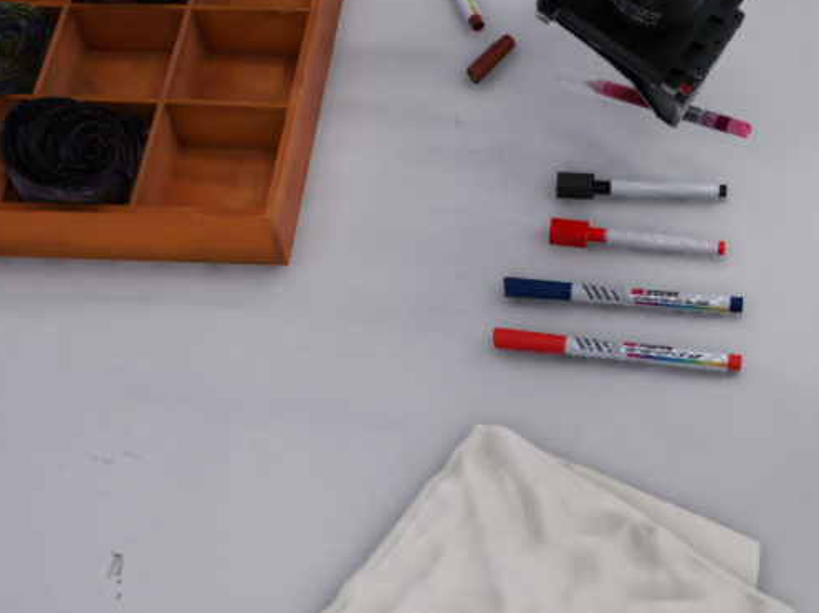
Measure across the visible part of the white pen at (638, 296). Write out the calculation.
Physical size ≈ 10.0 cm
Edge pixels: (571, 291), (742, 305)
Size in pixels = √((742 − 571)² + (305 − 291)²) = 172 px
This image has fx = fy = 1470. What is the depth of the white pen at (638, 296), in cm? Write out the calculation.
Depth = focal length × physical size / size in pixels = 1470 × 10.0 / 172 = 85.5 cm
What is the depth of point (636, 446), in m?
0.814
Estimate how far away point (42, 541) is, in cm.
80.1
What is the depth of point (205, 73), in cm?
99.3
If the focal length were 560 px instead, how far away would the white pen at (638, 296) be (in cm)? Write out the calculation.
Depth = focal length × physical size / size in pixels = 560 × 10.0 / 172 = 32.6 cm
